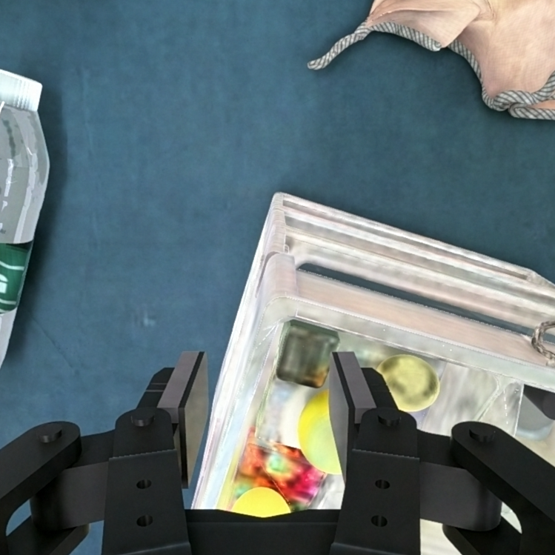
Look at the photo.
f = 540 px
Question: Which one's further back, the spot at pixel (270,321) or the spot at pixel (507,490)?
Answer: the spot at pixel (270,321)

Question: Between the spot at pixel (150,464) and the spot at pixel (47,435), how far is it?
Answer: around 2.9 cm

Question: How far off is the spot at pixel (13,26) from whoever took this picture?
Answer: around 37.4 cm

